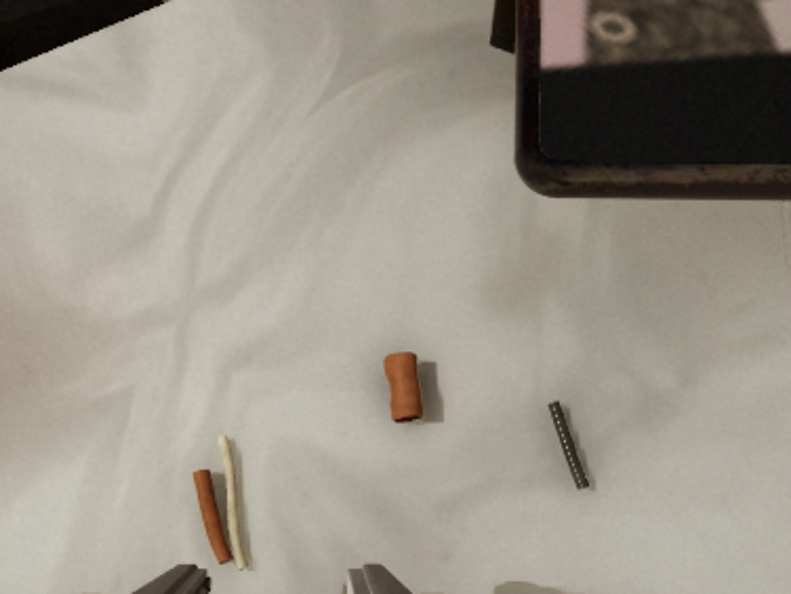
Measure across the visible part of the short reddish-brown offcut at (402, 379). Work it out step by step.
Physical span ≈ 1.7 cm
Edges: (398, 354), (409, 420)
Span in pixels = sqrt((409 - 398)^2 + (420 - 354)^2) = 67 px
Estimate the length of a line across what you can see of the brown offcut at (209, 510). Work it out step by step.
Physical span ≈ 2.4 cm
Edges: (199, 470), (224, 564)
Span in pixels = sqrt((224 - 199)^2 + (564 - 470)^2) = 97 px
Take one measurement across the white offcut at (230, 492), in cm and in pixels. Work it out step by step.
Physical span ≈ 3.4 cm
Edges: (223, 436), (241, 570)
Span in pixels = sqrt((241 - 223)^2 + (570 - 436)^2) = 135 px
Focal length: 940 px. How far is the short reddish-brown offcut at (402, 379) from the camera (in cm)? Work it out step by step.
Distance from the camera = focal length * physical span / span in pixels = 940 * 1.7 / 67 = 23.9 cm
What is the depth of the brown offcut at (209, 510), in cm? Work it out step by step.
Distance from the camera = focal length * physical span / span in pixels = 940 * 2.4 / 97 = 23.3 cm
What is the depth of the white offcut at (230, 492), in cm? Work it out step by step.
Distance from the camera = focal length * physical span / span in pixels = 940 * 3.4 / 135 = 23.7 cm
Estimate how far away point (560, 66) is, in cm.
17.4
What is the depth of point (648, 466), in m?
0.242
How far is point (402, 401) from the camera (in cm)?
23.9
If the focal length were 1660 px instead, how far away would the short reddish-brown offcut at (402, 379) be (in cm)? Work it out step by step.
Distance from the camera = focal length * physical span / span in pixels = 1660 * 1.7 / 67 = 42.1 cm
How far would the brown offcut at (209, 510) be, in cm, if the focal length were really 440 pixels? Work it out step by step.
Distance from the camera = focal length * physical span / span in pixels = 440 * 2.4 / 97 = 10.9 cm
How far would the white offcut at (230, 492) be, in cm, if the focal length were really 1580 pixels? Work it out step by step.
Distance from the camera = focal length * physical span / span in pixels = 1580 * 3.4 / 135 = 39.8 cm
